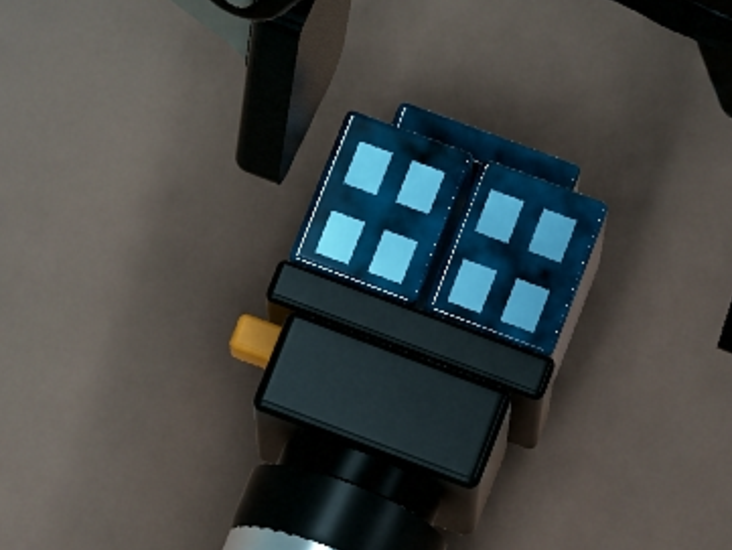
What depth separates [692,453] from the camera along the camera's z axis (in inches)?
23.76

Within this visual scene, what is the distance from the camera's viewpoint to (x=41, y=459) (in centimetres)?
60.6

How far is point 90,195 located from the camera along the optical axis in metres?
0.61

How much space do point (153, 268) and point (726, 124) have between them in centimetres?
7.6

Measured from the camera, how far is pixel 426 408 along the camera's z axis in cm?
57.6

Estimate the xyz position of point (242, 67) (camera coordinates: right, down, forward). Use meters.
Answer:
(-0.016, -0.027, 0.616)

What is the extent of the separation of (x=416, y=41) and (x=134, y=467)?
6.6 cm

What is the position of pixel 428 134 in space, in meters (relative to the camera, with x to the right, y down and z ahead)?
(0.008, -0.017, 0.592)

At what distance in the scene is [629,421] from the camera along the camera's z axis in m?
0.60

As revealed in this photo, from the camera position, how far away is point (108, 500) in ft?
1.98

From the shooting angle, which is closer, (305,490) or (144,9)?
(305,490)

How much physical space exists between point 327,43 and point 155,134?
4.5 cm

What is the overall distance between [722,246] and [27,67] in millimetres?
93

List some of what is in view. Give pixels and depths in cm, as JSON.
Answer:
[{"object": "switch", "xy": [424, 317], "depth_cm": 58.0}]

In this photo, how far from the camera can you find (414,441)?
575mm

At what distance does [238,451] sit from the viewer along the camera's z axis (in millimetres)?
605
